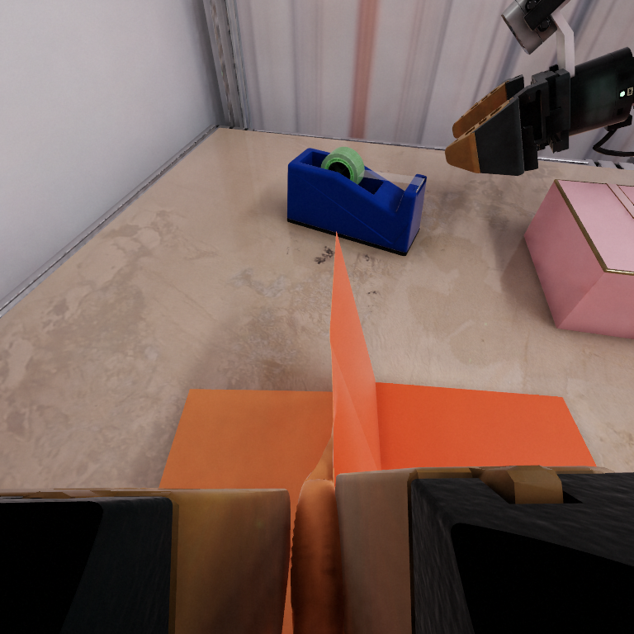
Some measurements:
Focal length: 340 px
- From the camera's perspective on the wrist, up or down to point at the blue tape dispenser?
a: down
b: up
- b
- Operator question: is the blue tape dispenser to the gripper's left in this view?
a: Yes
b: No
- b
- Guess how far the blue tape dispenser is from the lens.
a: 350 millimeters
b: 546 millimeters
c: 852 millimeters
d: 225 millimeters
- a
